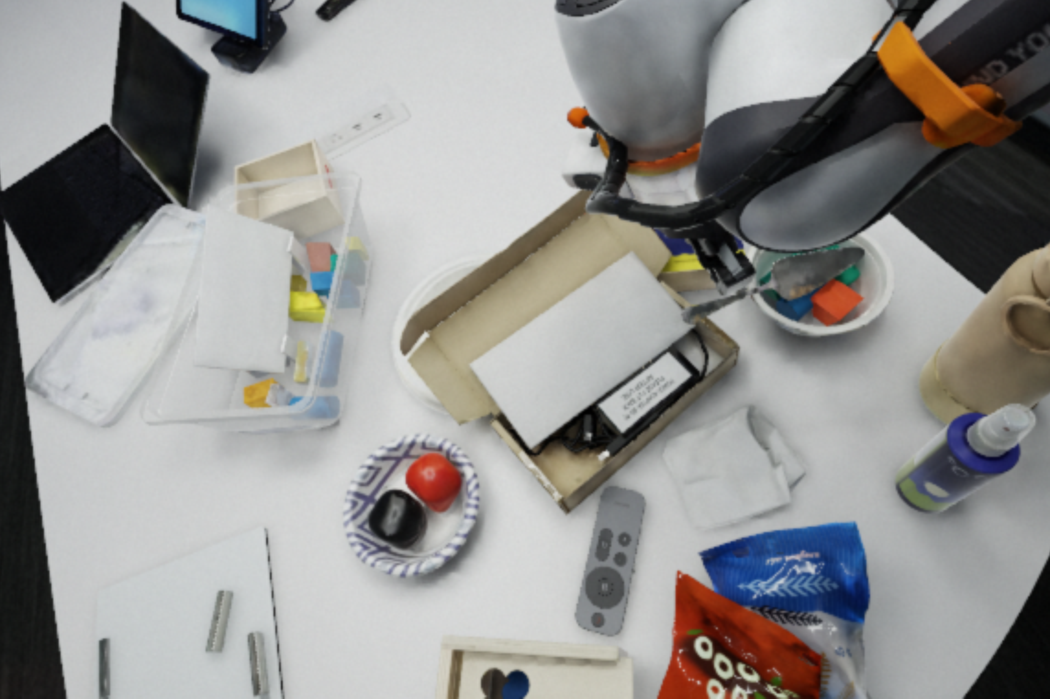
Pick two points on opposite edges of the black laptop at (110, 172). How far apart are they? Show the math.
Actual span ≈ 42.7 cm
Edge pixels: (40, 281), (188, 55)
Span in the image = √((188 - 40)² + (281 - 55)²) = 270 px
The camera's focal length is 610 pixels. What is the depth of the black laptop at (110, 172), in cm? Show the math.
Distance = focal length · actual span / span in the image = 610 · 42.7 / 270 = 96.5 cm
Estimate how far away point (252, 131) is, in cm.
107.3
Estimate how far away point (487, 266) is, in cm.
67.0
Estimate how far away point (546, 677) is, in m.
0.467
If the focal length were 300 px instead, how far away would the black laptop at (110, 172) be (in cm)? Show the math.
Distance = focal length · actual span / span in the image = 300 · 42.7 / 270 = 47.4 cm
